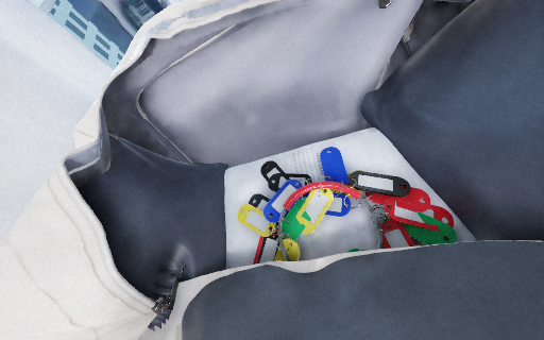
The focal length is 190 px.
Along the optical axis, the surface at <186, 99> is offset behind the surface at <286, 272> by 10.7 centimeters.
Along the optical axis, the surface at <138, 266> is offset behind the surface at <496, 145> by 2.2 centimeters.
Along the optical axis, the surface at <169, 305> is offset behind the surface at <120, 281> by 3.6 centimeters.
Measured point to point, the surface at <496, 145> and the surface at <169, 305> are 24.9 centimeters apart.
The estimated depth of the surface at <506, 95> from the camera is 11.3 centimeters.
